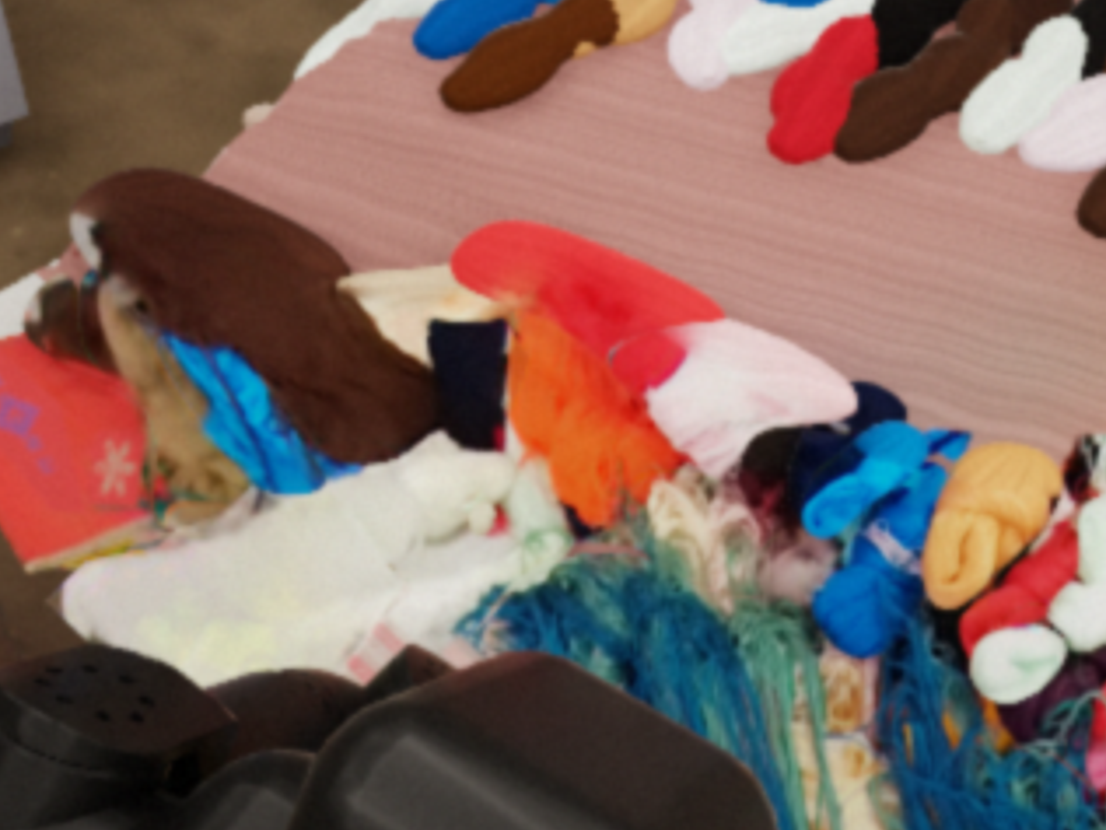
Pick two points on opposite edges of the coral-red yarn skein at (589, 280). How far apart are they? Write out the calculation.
Actual size ≈ 8.6 cm
Opposite edges: (564, 332), (606, 248)
Size in the image = √((606 - 564)² + (332 - 248)²) = 94 px
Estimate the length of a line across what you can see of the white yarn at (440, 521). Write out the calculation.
Actual size ≈ 15.3 cm
Opposite edges: (385, 563), (515, 466)
Size in the image = √((515 - 385)² + (563 - 466)²) = 162 px
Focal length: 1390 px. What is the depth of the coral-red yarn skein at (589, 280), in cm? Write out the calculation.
Depth = focal length · actual size / size in the image = 1390 · 8.6 / 94 = 127.2 cm
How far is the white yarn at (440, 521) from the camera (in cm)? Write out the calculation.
Depth = focal length · actual size / size in the image = 1390 · 15.3 / 162 = 131.3 cm
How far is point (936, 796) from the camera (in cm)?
111.3
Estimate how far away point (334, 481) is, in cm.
135.9
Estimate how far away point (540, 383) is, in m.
1.330
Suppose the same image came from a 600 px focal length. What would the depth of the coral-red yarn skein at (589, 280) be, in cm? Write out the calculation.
Depth = focal length · actual size / size in the image = 600 · 8.6 / 94 = 54.9 cm
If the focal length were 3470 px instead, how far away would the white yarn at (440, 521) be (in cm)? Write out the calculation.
Depth = focal length · actual size / size in the image = 3470 · 15.3 / 162 = 327.7 cm
